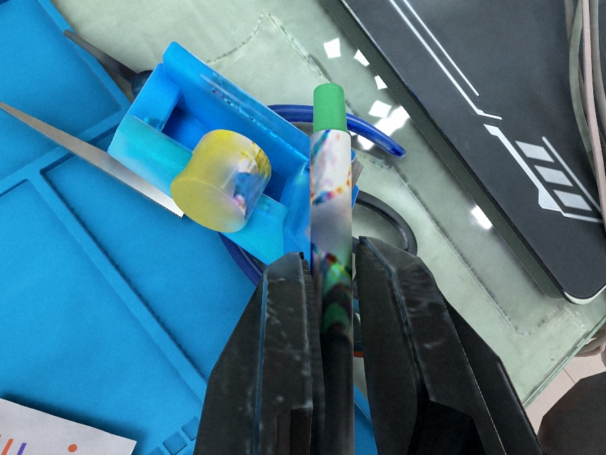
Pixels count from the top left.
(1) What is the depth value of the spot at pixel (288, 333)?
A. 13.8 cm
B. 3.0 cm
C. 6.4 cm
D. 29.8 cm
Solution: C
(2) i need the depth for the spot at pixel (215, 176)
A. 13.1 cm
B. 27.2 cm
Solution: A
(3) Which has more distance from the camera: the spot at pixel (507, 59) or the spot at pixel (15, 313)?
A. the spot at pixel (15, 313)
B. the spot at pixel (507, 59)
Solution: B
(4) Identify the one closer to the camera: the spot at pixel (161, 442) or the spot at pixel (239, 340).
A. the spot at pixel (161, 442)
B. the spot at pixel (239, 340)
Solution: B
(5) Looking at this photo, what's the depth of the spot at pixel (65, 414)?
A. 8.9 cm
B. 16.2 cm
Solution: B
